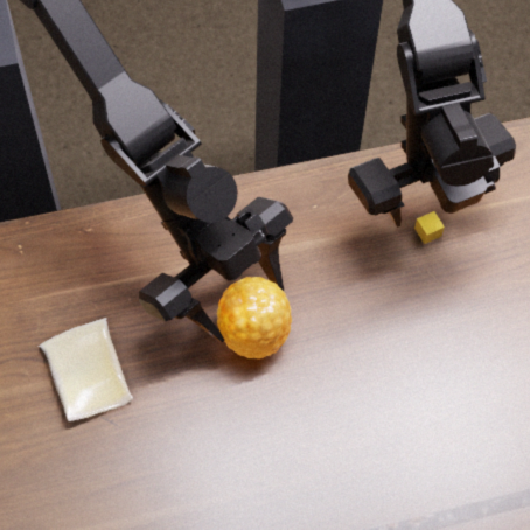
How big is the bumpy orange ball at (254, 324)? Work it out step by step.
Physical size ~ 9.3 cm
Edge pixels: (254, 276), (254, 358)
Size in pixels = 358 - 276 = 82 px
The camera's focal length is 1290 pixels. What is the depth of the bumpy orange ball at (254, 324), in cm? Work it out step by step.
Depth = focal length * physical size / size in pixels = 1290 * 9.3 / 82 = 146.3 cm
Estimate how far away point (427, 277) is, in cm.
153.0
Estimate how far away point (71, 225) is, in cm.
156.2
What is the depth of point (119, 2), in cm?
280.7
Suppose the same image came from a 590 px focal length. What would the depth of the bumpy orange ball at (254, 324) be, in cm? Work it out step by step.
Depth = focal length * physical size / size in pixels = 590 * 9.3 / 82 = 66.9 cm
